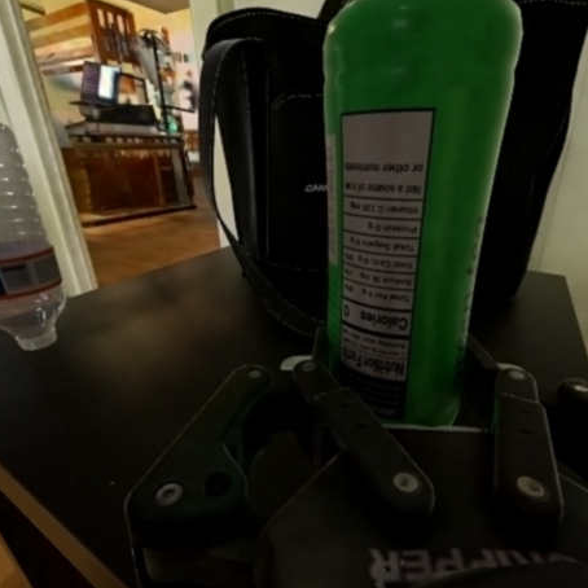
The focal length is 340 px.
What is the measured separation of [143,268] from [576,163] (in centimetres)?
192.0

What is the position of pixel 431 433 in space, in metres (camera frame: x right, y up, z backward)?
(0.039, -0.039, -0.090)

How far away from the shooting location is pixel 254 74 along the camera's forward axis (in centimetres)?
37.5

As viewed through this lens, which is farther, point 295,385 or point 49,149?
point 49,149

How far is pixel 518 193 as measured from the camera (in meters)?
0.342

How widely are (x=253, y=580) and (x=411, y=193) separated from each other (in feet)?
0.335

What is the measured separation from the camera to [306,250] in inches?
15.96

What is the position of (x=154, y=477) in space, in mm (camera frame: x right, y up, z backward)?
(-29, -40, -78)

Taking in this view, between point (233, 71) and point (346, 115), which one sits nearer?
point (346, 115)

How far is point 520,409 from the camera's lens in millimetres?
87

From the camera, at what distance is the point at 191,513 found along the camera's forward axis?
0.229ft

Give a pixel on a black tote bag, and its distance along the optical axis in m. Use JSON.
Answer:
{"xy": [273, 167], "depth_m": 0.399}

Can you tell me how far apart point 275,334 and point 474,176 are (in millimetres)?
268

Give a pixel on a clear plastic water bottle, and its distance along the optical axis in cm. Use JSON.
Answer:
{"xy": [21, 290], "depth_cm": 30.3}

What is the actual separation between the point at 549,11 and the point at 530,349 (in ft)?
1.016

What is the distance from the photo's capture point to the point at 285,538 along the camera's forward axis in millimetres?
66

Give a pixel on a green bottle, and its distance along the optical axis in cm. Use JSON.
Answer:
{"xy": [411, 214], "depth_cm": 10.1}

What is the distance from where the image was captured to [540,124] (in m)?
0.323

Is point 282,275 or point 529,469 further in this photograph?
point 282,275

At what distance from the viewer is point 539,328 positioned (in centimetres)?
32.7
